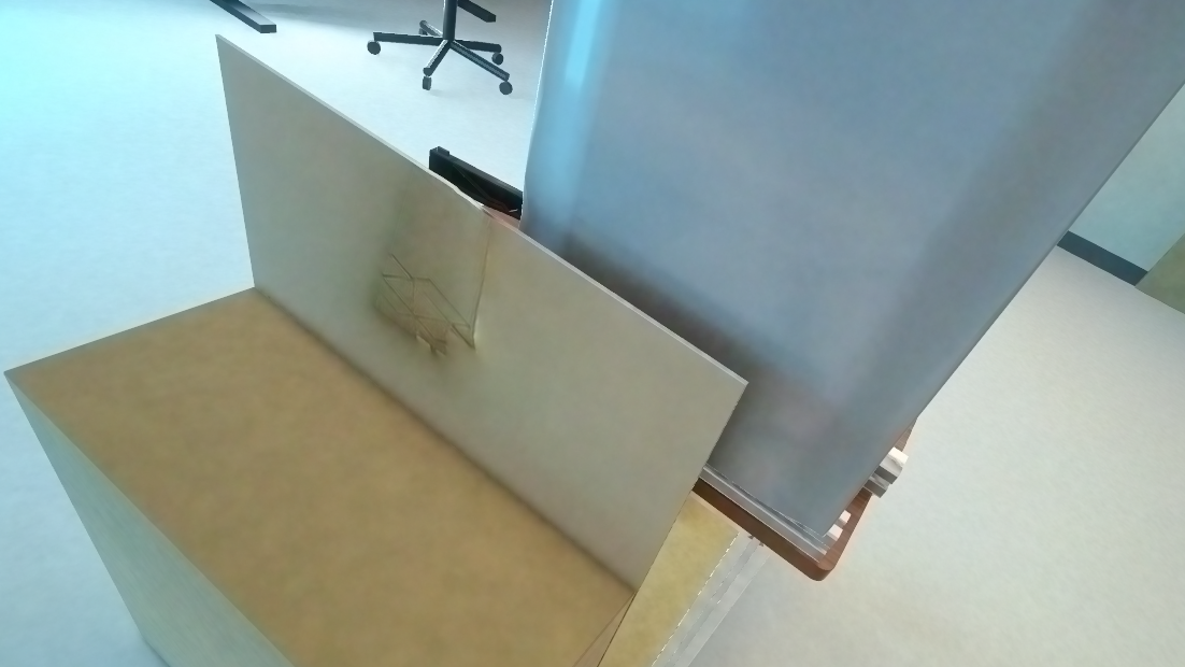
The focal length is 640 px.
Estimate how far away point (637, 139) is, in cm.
47.3
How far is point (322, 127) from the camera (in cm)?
60.5
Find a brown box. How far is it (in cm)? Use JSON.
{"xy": [416, 651], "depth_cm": 56.7}
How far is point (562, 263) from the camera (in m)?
0.52
